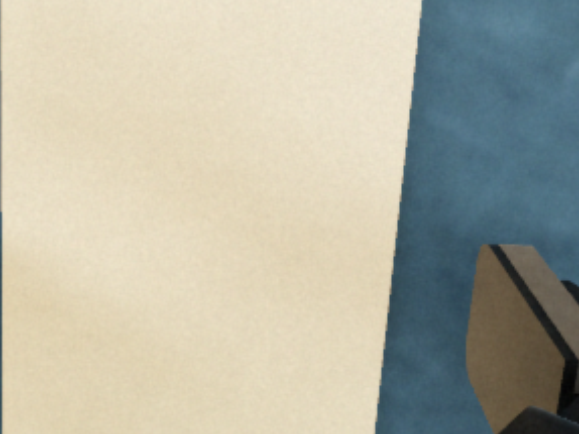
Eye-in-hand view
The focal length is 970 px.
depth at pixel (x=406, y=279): 7.0in.
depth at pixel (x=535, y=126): 6.7in.
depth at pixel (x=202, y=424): 7.3in.
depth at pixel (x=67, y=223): 6.7in.
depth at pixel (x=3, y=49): 6.2in.
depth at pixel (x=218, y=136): 6.5in.
